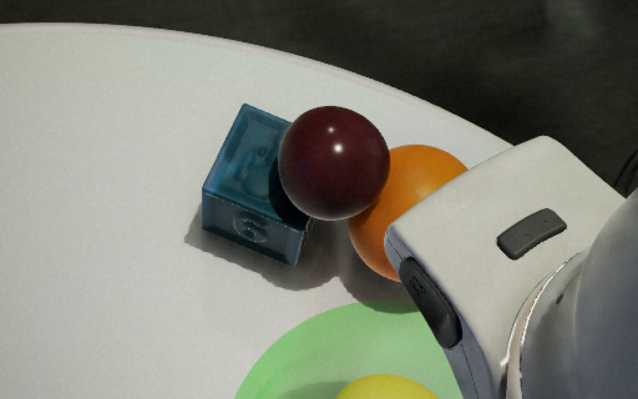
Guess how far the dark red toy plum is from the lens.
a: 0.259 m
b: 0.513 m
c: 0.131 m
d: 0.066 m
b
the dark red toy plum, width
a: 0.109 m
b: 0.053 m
b
